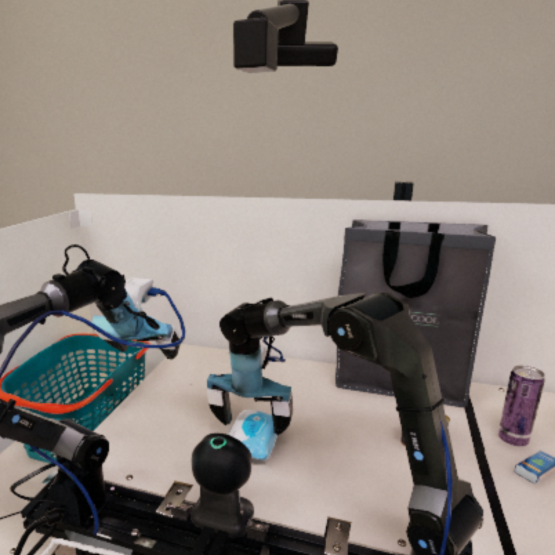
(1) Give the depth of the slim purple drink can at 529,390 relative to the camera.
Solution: 96.3 cm.
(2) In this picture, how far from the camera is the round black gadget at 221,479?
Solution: 69.4 cm.
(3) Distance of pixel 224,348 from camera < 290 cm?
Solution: Yes.
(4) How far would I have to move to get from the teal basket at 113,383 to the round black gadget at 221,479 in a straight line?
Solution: 52.2 cm.
